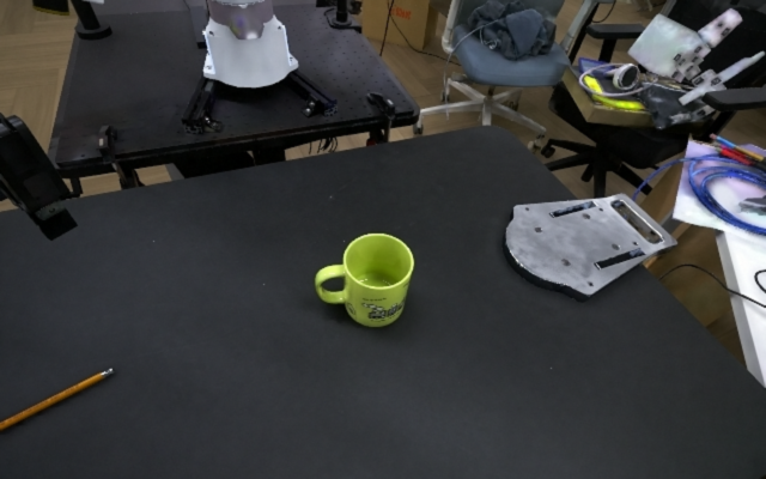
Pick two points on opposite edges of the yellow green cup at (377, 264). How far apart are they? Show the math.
Real size ≈ 12.0 cm
Edge pixels: (347, 312), (394, 237)
Size in the image = √((394 − 347)² + (312 − 237)²) = 89 px
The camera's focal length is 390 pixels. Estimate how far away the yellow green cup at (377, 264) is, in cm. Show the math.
Depth = focal length × real size / size in the image = 390 × 12.0 / 89 = 52.6 cm
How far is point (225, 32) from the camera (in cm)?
68.9
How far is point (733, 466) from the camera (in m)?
0.438
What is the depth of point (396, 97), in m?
0.847
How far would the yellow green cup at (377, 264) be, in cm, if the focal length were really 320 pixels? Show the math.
Depth = focal length × real size / size in the image = 320 × 12.0 / 89 = 43.1 cm
